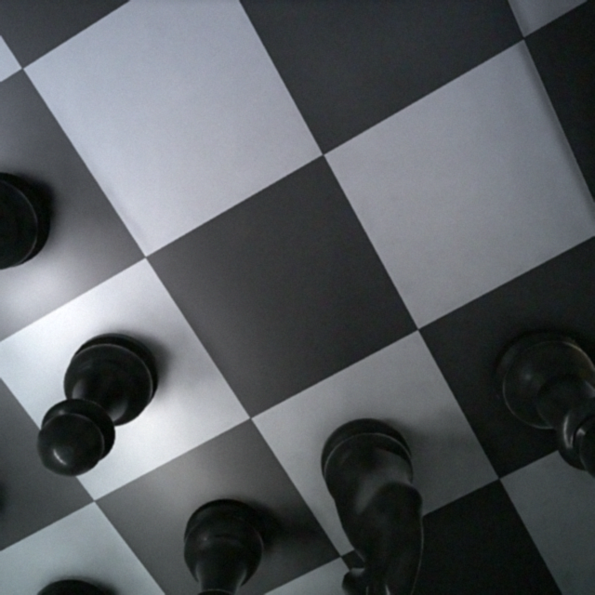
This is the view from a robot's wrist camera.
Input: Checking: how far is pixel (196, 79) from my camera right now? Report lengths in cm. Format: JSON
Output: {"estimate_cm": 8.0}
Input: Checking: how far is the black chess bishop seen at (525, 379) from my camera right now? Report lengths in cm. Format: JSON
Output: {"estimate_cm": 8.4}
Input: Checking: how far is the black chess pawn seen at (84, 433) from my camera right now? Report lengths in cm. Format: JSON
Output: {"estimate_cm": 6.9}
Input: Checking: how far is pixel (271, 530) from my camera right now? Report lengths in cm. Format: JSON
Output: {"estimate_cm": 9.8}
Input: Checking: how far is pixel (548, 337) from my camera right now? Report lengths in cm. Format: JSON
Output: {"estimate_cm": 8.7}
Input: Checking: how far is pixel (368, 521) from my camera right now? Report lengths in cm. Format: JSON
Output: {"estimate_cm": 7.6}
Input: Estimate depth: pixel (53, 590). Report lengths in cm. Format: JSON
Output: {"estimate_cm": 9.8}
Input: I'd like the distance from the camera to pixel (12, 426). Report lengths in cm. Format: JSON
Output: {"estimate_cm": 9.2}
